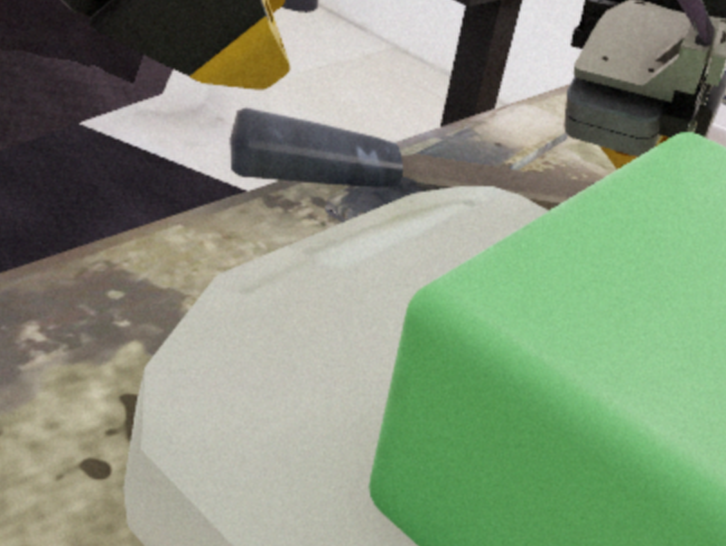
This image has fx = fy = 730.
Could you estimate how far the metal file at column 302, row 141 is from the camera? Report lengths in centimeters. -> 34.3 centimetres.
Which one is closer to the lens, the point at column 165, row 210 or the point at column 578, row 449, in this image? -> The point at column 578, row 449.
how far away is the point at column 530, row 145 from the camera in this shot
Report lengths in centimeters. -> 41.9 centimetres.
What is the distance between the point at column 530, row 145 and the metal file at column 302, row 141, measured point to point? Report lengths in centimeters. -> 14.7 centimetres.
